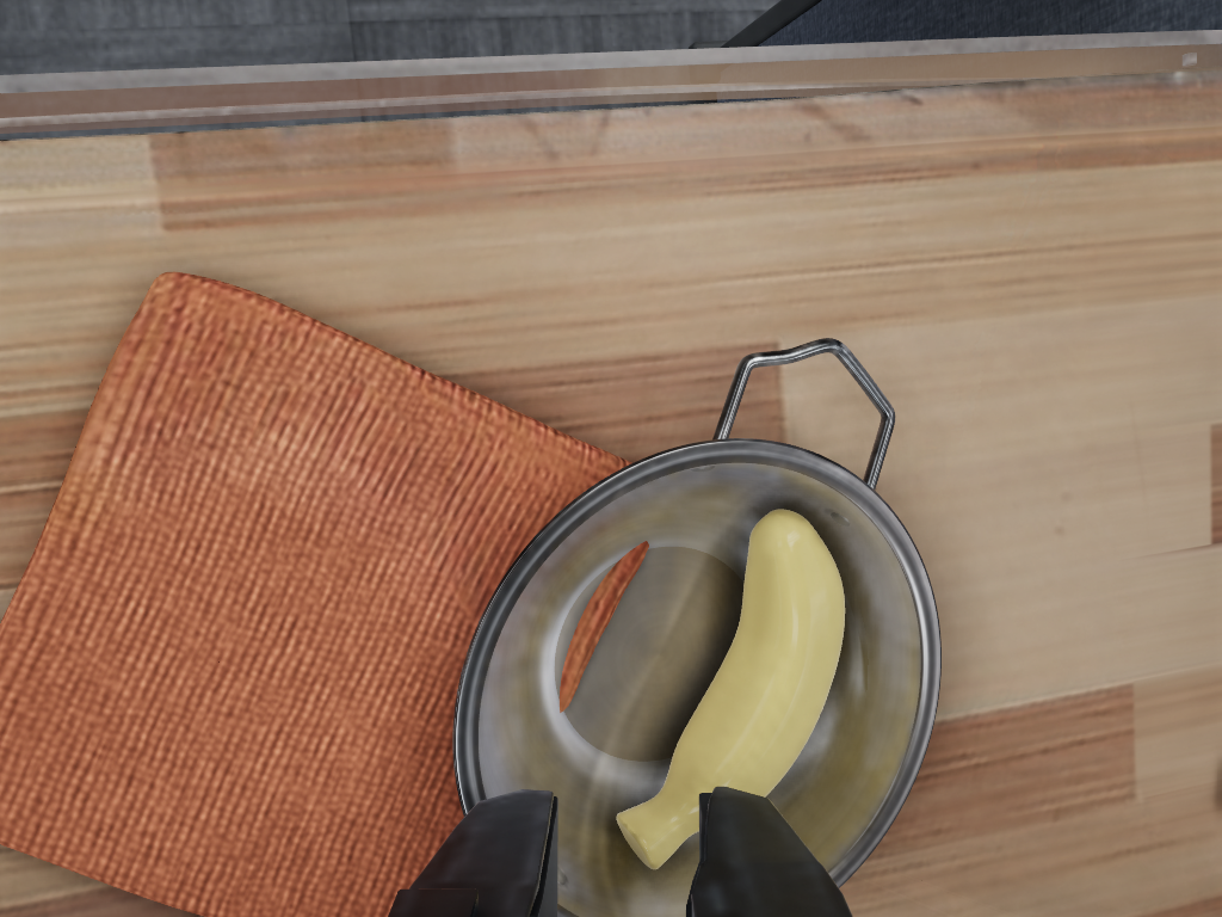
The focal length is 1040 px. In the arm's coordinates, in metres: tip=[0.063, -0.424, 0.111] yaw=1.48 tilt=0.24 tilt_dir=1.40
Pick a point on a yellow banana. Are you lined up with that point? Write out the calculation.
Yellow banana: at (803, 597)
Where the gripper would land: (569, 737)
Offset right in the image ~ 0.042 m
Offset up in the image ~ 0.031 m
Image right, in the arm's axes = (cos(yaw), sin(yaw)) = (cos(1.48), sin(1.48)) = (0.091, 0.996)
Image up, in the arm's axes = (-sin(yaw), cos(yaw)) = (-0.996, 0.091)
Move = offset right * image right + offset up * image up = 0.042 * (0.091, 0.996) + 0.031 * (-0.996, 0.091) = (-0.027, 0.045) m
Goal = tip + move = (0.063, -0.424) + (-0.027, 0.045) = (0.036, -0.379) m
Distance to move = sqrt((-0.027)**2 + 0.045**2) = 0.052 m
Lined up (within 0.02 m)? 0.052 >= 0.02, so no
